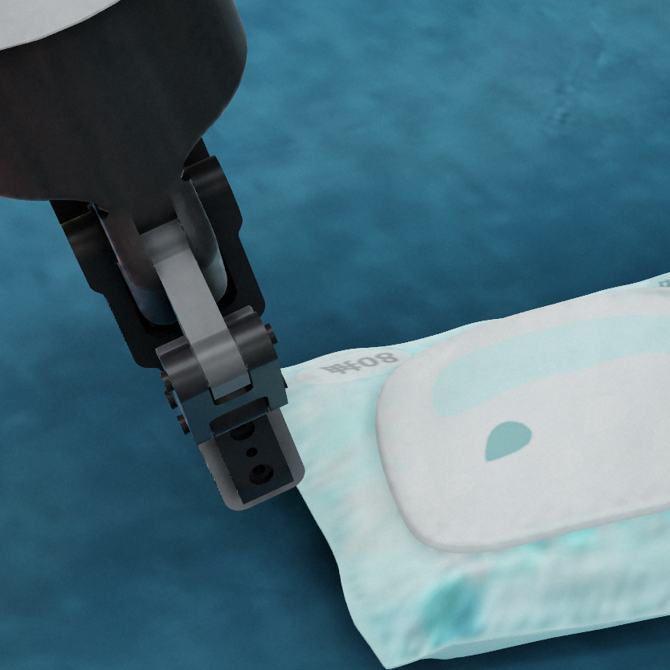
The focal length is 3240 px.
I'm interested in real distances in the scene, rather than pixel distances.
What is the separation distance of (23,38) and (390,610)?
0.222 metres

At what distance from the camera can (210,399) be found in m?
0.731

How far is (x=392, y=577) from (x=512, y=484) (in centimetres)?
4.1

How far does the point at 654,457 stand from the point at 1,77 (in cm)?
24.6

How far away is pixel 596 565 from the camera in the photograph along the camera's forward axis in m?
0.846

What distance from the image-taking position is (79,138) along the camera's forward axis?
0.702 m

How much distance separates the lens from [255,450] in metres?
0.799

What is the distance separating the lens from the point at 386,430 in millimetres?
862

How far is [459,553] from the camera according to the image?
0.840 meters

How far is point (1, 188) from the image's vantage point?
71.8 cm

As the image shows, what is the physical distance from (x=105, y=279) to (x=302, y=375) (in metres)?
0.147

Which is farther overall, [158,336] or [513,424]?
[513,424]

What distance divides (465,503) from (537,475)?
0.073 feet

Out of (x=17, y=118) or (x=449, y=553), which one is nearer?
(x=17, y=118)

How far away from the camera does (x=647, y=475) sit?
0.856 m

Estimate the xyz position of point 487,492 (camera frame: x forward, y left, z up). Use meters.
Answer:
(0.849, -0.040, -0.041)

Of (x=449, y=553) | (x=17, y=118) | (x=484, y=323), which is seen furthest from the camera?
(x=484, y=323)

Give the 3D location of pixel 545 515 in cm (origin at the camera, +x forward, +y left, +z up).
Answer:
(84.5, -5.5, -4.7)

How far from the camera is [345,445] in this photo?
2.847 ft

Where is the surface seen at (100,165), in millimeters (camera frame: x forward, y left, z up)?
(708, 51, 37)

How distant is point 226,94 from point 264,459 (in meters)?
0.117

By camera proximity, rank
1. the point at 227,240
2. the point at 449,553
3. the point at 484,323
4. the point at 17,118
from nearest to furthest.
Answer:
1. the point at 17,118
2. the point at 227,240
3. the point at 449,553
4. the point at 484,323

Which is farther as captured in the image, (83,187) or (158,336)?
(158,336)
